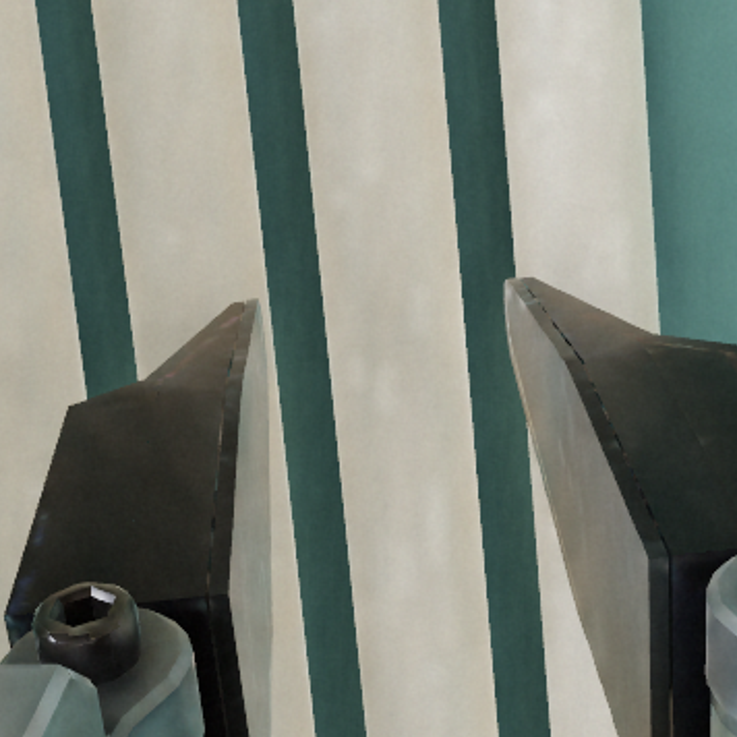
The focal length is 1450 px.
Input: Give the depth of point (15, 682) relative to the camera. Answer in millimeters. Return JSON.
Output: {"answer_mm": 61}
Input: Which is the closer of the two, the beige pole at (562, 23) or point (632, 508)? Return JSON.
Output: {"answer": "point (632, 508)"}
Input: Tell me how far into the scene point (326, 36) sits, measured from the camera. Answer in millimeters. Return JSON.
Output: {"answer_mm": 152}
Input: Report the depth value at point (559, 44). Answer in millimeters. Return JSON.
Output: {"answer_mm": 152}
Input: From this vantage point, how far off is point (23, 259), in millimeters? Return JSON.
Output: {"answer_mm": 157}
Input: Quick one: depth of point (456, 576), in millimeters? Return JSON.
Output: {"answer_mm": 166}
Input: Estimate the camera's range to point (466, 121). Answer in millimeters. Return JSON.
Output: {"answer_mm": 171}
